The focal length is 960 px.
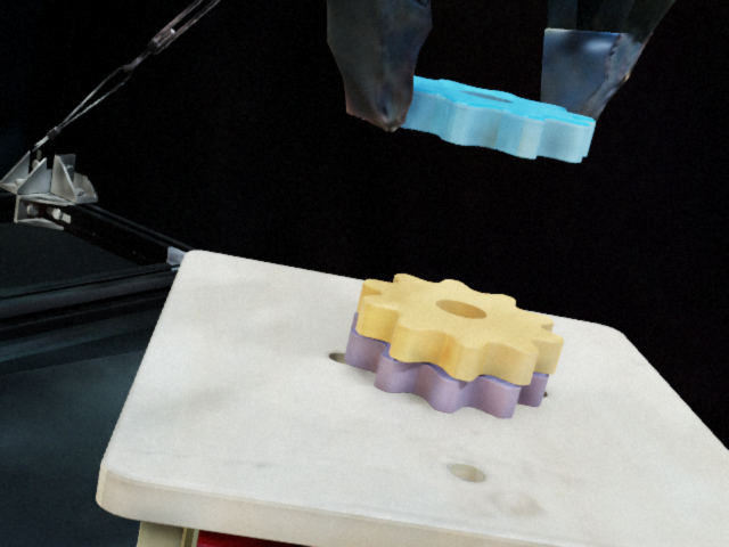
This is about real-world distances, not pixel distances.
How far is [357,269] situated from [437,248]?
57mm

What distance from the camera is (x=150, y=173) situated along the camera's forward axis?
2.134 ft

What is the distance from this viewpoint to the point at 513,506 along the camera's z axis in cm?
19.2

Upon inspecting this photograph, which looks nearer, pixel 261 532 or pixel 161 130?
pixel 261 532

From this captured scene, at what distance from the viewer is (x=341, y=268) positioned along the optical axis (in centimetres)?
57.5

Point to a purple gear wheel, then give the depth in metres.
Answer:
(434, 388), 0.230 metres

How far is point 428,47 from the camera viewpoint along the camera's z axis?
1.721 feet

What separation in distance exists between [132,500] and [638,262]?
354 mm

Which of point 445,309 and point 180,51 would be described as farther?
point 180,51

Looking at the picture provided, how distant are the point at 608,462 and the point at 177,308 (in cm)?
11.8

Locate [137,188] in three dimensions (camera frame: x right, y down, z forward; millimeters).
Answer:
(-156, -58, 659)

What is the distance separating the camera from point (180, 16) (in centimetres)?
58.9

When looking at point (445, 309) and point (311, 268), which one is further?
point (311, 268)

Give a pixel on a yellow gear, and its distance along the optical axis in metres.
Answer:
(464, 344), 0.224 metres

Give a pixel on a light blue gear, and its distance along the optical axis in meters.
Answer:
(475, 124), 0.208 meters

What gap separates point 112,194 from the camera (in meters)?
0.677

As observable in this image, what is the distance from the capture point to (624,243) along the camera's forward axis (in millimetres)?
479

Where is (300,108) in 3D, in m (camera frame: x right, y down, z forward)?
(-0.039, -0.099, 0.576)

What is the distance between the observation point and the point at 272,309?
0.898ft

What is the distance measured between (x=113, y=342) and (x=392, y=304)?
303 mm
